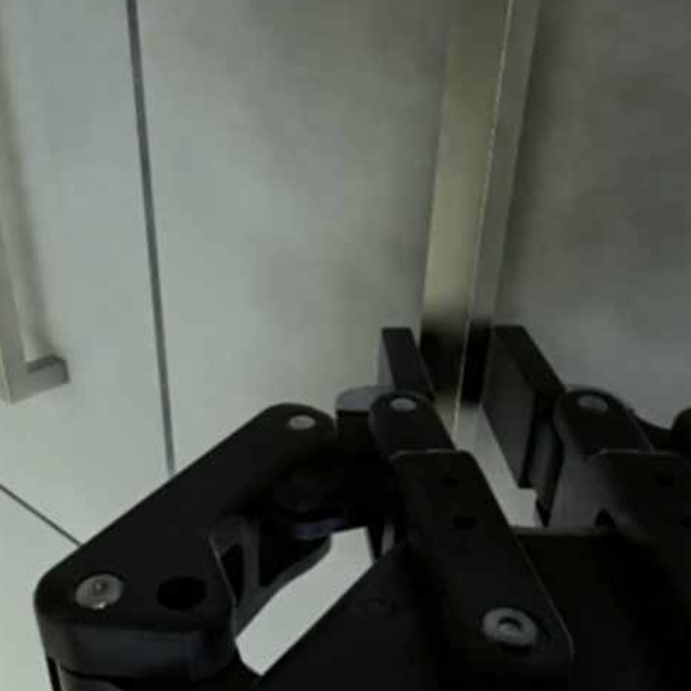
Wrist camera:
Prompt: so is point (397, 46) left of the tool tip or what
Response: yes

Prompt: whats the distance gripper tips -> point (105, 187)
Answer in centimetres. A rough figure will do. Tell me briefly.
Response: Straight-line range from the fingertips to point (105, 187): 17 cm.

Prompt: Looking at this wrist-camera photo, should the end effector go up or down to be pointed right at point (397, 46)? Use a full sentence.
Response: In the camera picture, the vertical way to aim at point (397, 46) is up.

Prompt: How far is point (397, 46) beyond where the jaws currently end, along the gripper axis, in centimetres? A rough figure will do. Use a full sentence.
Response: Projected onto the approach axis, the distance from the fingertips to point (397, 46) comes to 4 cm.

